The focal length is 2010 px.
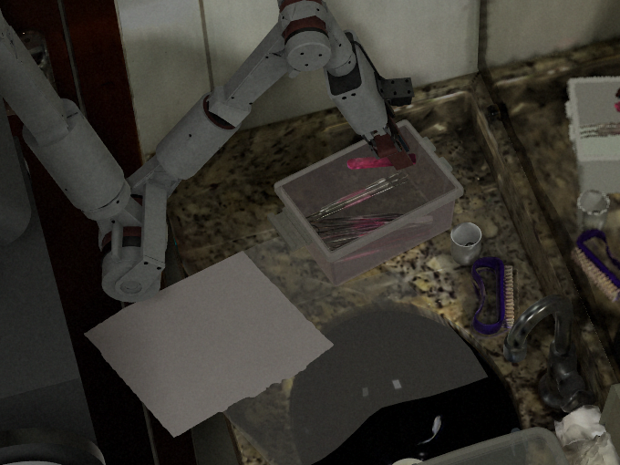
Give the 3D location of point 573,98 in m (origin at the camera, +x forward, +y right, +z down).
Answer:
(2.127, 0.278, -0.142)

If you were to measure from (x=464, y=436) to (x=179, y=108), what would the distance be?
52.4cm

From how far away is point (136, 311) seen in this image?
2.425 metres

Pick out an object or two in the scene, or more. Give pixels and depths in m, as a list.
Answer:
- clear plastic box (439, 199): 2.402 m
- white paper sheet (207, 366): 2.374 m
- dark grey tap (563, 381): 2.274 m
- paper wad (573, 428): 2.241 m
- silver dental instrument (329, 210): 2.491 m
- metallic instrument (381, 222): 2.477 m

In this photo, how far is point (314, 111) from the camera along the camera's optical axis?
8.170 ft

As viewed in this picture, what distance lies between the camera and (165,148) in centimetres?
222.3

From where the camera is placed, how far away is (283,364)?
7.778 feet

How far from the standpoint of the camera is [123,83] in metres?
2.331

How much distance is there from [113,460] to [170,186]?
0.810 metres

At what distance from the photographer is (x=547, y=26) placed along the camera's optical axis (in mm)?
2156

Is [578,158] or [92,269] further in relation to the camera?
[92,269]

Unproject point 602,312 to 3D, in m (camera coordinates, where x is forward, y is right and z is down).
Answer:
(2.222, 0.323, 0.088)

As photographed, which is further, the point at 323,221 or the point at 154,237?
the point at 323,221

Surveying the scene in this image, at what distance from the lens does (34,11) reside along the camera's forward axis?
7.227 ft

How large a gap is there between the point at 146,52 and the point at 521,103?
1.440 ft

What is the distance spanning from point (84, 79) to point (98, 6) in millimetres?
116

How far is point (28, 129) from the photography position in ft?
6.889

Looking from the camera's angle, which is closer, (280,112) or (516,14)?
(516,14)
